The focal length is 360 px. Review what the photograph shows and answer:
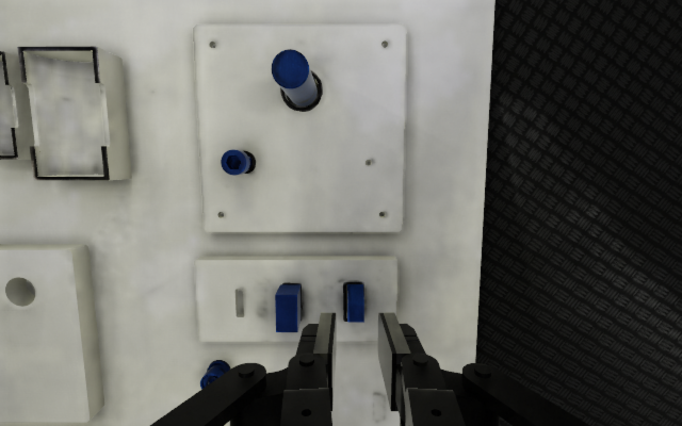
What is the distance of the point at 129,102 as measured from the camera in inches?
7.94

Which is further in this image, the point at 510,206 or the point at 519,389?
the point at 510,206

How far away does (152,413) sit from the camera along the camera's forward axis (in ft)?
0.750

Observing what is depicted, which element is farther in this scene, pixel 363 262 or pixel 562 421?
pixel 363 262

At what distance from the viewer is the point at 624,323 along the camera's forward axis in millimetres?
226

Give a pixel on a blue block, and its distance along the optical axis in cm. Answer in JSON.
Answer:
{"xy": [356, 302], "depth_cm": 19.3}

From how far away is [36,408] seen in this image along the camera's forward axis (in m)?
0.213

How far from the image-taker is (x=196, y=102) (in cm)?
20.2

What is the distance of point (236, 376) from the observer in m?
0.110

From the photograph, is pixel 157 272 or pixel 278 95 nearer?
pixel 278 95

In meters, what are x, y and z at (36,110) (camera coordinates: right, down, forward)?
(-0.157, -0.053, 0.187)

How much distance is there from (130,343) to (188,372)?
3.9 centimetres

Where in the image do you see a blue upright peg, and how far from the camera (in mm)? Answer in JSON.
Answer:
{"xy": [296, 67], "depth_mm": 151}

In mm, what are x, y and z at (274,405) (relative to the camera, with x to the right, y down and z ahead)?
(-20, 58, 110)

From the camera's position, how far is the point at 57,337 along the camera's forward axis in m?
0.207

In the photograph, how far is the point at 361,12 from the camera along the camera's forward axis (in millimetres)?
195

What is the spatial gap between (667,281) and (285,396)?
250mm

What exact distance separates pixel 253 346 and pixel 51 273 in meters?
0.120

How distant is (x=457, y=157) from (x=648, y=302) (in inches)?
6.02
